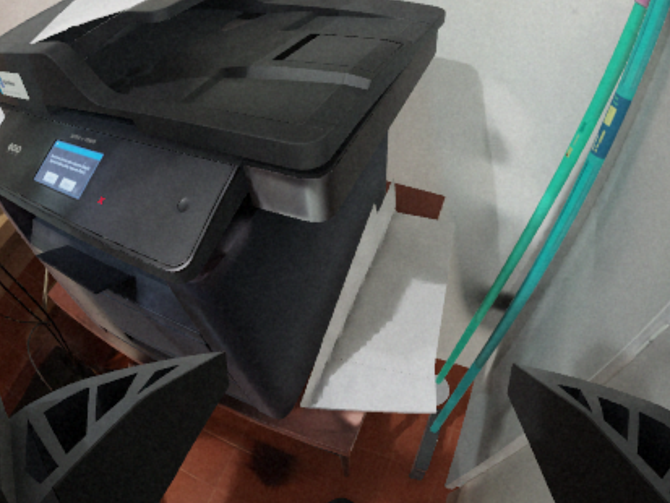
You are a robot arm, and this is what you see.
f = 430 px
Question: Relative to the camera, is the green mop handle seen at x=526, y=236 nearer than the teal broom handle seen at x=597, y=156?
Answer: no

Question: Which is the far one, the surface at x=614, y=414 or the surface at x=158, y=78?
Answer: the surface at x=158, y=78

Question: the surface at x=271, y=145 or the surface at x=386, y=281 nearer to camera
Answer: the surface at x=271, y=145

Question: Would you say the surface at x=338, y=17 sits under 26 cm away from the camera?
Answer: no

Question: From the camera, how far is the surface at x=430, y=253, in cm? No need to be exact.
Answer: approximately 71 cm

